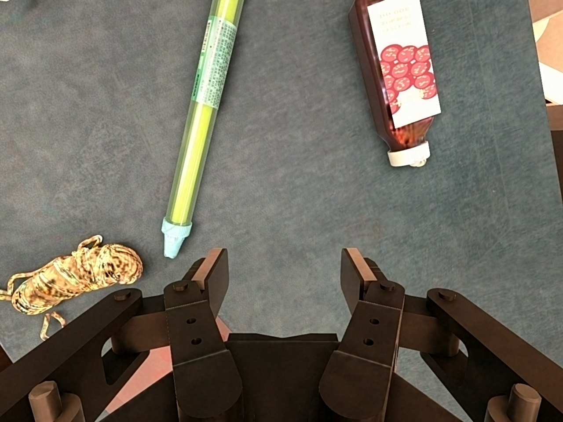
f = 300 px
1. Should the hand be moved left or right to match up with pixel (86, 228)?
Left
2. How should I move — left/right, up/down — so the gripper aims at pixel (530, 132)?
Right: 27.3 centimetres, up: 6.7 centimetres
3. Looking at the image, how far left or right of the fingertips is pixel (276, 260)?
Left: 1.1 centimetres
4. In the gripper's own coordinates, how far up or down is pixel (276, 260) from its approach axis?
Down: 8.8 centimetres
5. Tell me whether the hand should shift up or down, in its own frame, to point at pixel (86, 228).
Down
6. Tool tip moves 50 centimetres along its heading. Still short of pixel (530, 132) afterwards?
No
